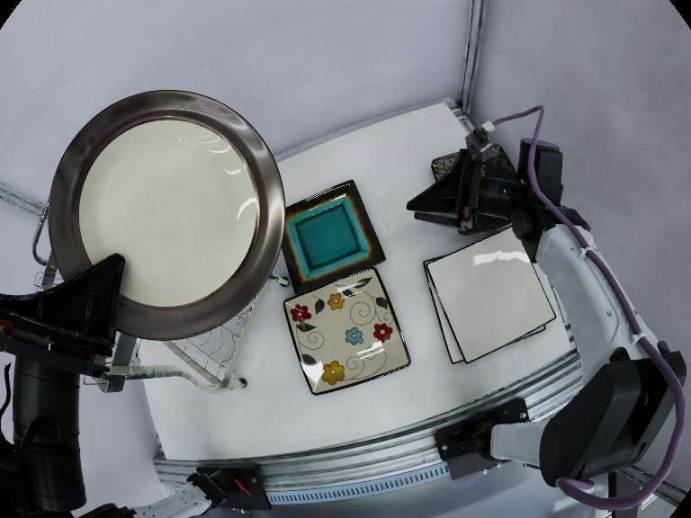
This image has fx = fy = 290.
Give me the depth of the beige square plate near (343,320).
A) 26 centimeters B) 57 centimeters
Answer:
B
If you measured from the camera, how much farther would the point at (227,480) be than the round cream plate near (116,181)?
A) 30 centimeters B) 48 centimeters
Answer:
A
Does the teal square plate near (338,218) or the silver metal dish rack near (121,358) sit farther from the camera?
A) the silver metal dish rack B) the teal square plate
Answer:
B
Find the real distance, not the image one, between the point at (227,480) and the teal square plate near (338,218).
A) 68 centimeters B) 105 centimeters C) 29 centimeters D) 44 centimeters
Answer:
A
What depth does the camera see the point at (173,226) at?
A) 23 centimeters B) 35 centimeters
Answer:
A
